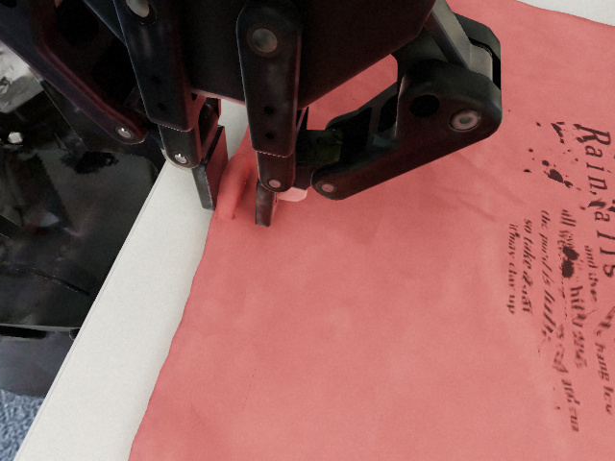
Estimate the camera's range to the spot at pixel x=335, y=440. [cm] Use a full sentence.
Relative to the camera, the spot at pixel x=335, y=440 sits at a depth of 13.3 cm.
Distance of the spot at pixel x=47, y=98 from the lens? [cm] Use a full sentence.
The camera is separated from the spot at pixel x=47, y=98 by 90.3 cm.
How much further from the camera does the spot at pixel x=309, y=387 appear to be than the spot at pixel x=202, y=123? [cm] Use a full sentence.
Along the optical axis, the spot at pixel x=309, y=387 is offset behind the spot at pixel x=202, y=123 by 2.1 cm.
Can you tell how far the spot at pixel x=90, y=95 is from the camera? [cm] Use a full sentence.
The z-distance from the camera to the spot at pixel x=90, y=95 is 9.8 cm.
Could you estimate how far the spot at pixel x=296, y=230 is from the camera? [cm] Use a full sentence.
The camera sees the spot at pixel x=296, y=230 at a depth of 16.4 cm.
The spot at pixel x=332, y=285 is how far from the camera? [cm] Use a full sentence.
In this image, the depth of the spot at pixel x=332, y=285 is roughly 15.8 cm.
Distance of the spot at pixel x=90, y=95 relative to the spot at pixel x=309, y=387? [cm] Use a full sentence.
The spot at pixel x=309, y=387 and the spot at pixel x=90, y=95 are 12.9 cm apart.
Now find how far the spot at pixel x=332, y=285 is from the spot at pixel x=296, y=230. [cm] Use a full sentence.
Taking depth into account, the spot at pixel x=296, y=230 and the spot at pixel x=332, y=285 are 3.1 cm apart.
